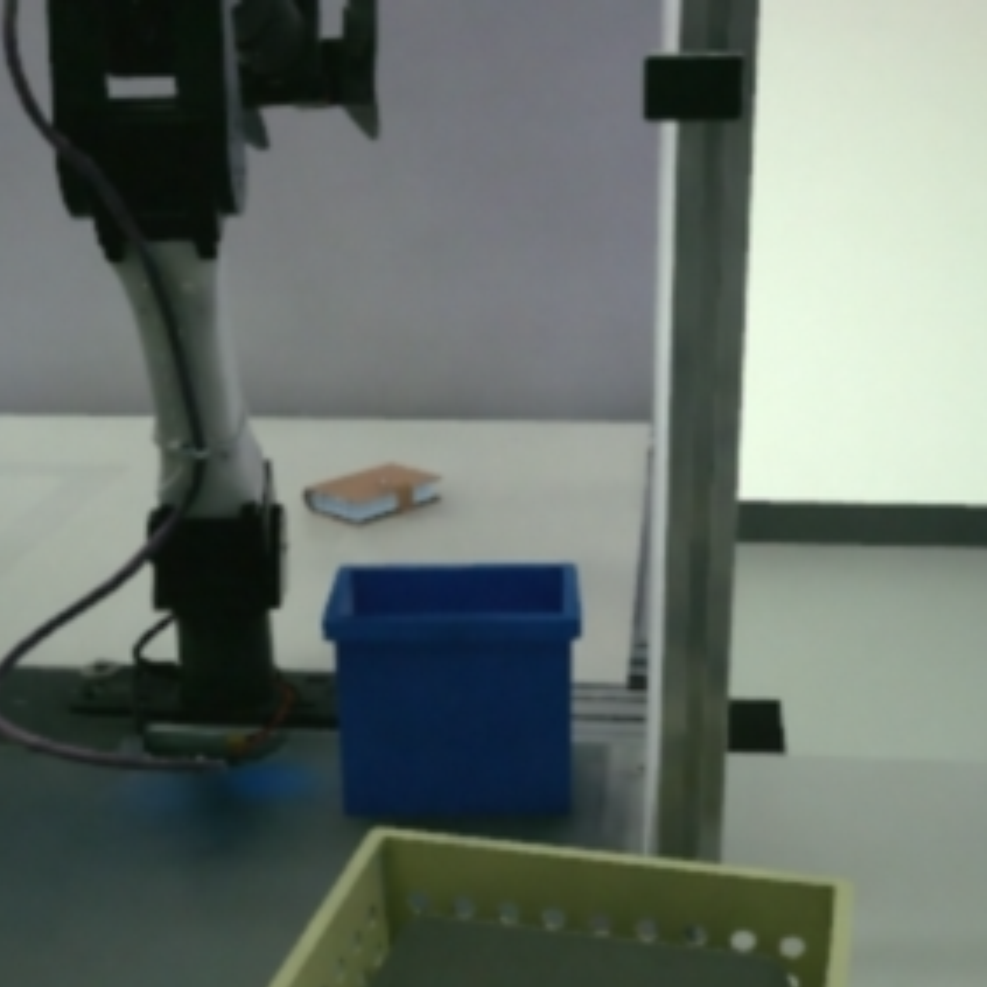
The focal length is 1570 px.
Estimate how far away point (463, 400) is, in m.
1.790
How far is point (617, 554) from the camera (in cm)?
130.7
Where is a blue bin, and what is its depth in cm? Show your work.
Location: (502, 663)
Edge pixels: (451, 564), (451, 815)
Span in the image = 815 - 564 = 251 px
True span ≈ 14.6 cm
Depth = focal length × true span / span in the image = 1570 × 14.6 / 251 = 91.3 cm
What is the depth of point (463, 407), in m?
1.794
